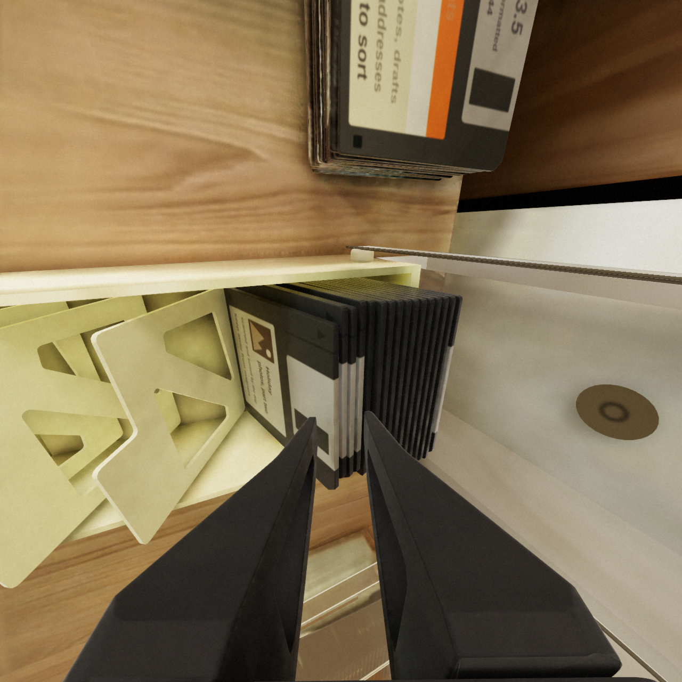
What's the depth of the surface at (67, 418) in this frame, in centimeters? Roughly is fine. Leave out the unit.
14

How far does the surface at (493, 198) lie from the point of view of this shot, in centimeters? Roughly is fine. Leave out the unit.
53

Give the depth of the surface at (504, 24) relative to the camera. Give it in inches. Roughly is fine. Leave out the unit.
5

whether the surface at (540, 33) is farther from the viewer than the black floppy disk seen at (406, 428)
Yep

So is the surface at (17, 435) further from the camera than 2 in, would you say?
Yep

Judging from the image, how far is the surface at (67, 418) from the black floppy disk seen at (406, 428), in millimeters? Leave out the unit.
177

